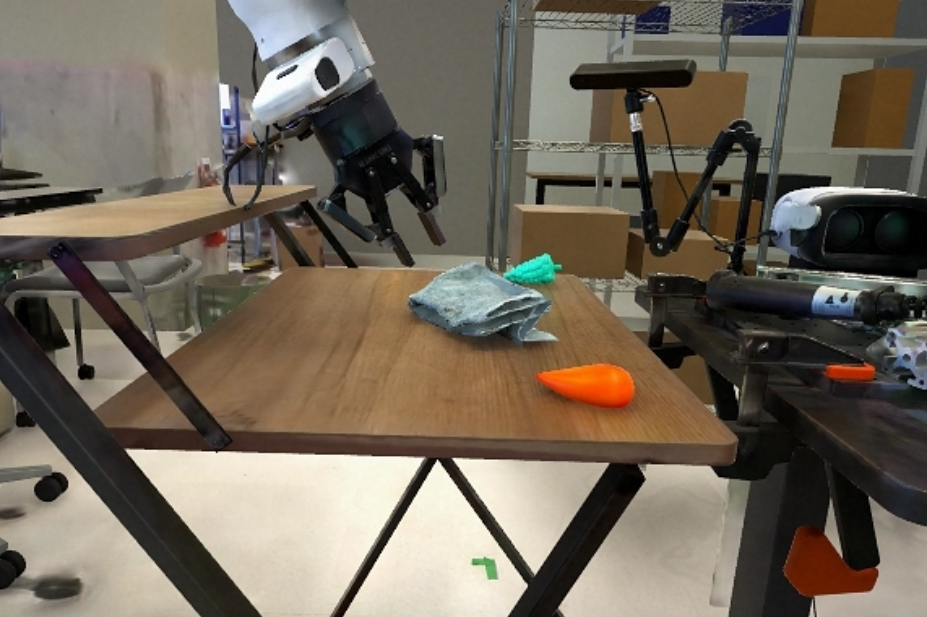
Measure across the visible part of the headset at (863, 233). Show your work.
Physical span ≈ 9.8 cm
Edge pixels: (862, 269), (866, 188)
Span in pixels = √((866 - 862)² + (269 - 188)²) = 81 px
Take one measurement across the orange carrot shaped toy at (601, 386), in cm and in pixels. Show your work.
Physical span ≈ 6.7 cm
Edge pixels: (545, 386), (633, 386)
Span in pixels = 633 - 545 = 88 px
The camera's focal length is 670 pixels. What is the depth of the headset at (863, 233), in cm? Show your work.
Distance = focal length · physical span / span in pixels = 670 · 9.8 / 81 = 81.1 cm
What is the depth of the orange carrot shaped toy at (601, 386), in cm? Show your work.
Distance = focal length · physical span / span in pixels = 670 · 6.7 / 88 = 51.0 cm
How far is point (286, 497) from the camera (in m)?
1.738
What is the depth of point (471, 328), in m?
0.661
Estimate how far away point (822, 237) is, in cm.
77.0
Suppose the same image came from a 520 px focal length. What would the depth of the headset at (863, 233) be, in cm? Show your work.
Distance = focal length · physical span / span in pixels = 520 · 9.8 / 81 = 62.9 cm
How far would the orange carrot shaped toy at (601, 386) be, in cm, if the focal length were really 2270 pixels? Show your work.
Distance = focal length · physical span / span in pixels = 2270 · 6.7 / 88 = 172.8 cm
